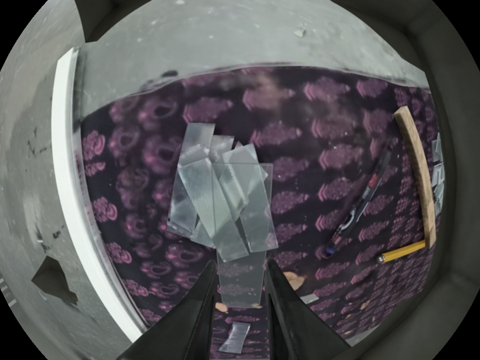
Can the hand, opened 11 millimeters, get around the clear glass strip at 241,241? no
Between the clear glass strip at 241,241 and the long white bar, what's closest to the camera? The clear glass strip sits closer.
